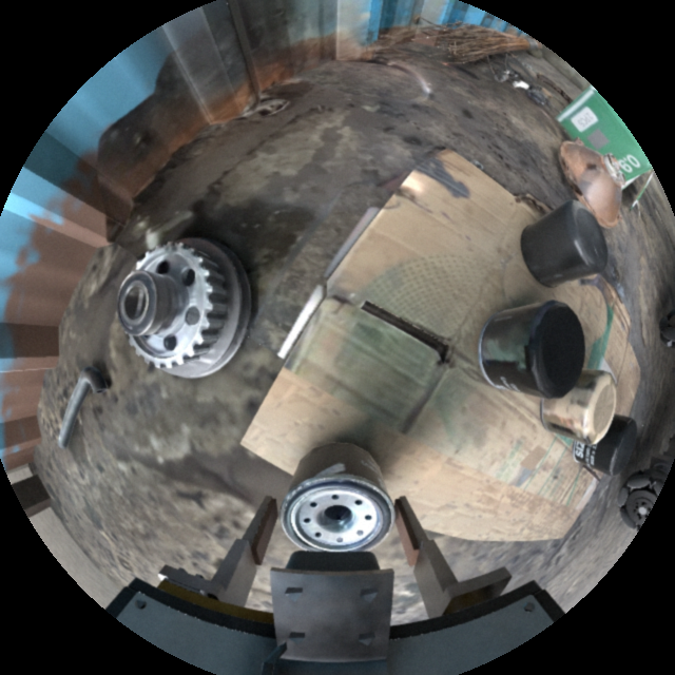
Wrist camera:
How big is the gap between the gripper tips and the rusty headlight bowl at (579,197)? Use centimeters.

42.9

Left/right offset of the surface at (216,522) with respect to the end effector? Use centimeters.

left by 11.7

to point at the surface at (520,242) how must the gripper move in left right and up down
Use centimeters.

right by 17.5, up by 19.8

Tell me the sideways offset of the surface at (541,471) relative to the end effector. Use centimeters.

right by 21.8

Question for the scene: gripper goes 8.3 cm ahead in its facing direction — is the surface at (216,522) still beyond it? True or false?

false

